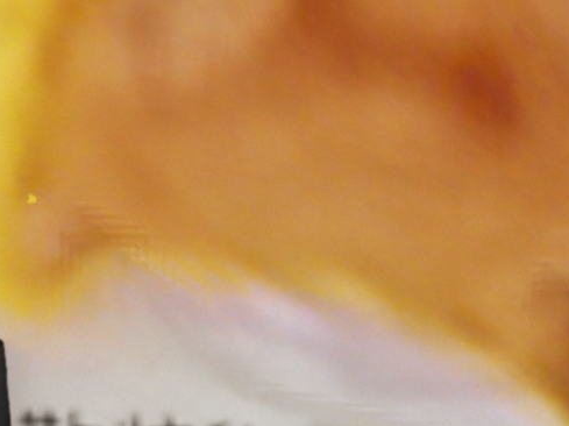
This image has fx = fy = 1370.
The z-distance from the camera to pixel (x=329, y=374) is 126 millimeters.
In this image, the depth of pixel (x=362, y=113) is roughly 118 millimeters.
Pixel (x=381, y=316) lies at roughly 122 millimeters from the camera.
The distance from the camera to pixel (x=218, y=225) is 121 millimeters.
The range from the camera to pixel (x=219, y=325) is 127 millimeters.
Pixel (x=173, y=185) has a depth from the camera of 120 millimeters.
